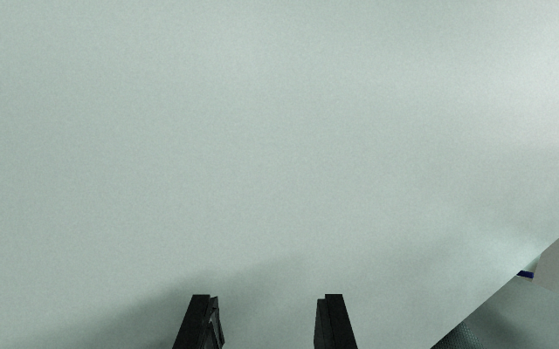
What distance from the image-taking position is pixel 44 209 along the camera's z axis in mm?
87

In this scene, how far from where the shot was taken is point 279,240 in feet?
0.48

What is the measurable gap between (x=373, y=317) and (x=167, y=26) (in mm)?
256

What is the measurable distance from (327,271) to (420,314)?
18.4 cm

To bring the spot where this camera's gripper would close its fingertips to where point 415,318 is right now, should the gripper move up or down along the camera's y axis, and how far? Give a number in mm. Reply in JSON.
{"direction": "down", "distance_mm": 97}

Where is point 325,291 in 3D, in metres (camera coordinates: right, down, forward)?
(0.032, 0.083, 0.182)

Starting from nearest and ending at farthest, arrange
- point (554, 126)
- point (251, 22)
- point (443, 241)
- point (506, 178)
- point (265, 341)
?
point (251, 22)
point (265, 341)
point (443, 241)
point (506, 178)
point (554, 126)

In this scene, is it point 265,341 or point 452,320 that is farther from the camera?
point 452,320

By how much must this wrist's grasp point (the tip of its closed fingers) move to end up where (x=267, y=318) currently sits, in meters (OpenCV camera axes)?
(-0.003, 0.029, 0.054)

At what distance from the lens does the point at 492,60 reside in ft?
0.78

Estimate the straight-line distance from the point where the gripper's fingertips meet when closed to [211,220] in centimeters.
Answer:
4.9

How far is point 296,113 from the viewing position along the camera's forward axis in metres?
0.13

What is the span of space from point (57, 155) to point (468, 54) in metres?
0.28

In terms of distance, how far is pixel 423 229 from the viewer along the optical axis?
24.1 centimetres

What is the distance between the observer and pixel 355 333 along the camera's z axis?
0.22 metres

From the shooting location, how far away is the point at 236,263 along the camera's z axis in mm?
135

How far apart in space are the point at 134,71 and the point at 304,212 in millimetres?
108

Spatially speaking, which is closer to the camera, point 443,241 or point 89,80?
point 89,80

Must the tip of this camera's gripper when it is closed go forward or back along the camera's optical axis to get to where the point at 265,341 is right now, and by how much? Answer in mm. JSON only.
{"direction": "forward", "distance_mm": 57}

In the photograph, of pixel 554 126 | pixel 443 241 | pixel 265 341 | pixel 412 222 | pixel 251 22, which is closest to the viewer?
pixel 251 22

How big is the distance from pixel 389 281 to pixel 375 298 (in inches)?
0.83

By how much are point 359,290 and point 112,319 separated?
16.9cm

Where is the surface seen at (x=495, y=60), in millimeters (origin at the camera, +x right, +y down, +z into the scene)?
(201, -106, 240)

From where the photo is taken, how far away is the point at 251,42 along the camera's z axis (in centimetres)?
11.2

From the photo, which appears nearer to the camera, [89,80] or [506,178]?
[89,80]

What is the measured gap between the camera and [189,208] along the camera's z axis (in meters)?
0.11

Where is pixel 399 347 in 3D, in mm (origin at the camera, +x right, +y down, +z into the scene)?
(128, 185, 275)
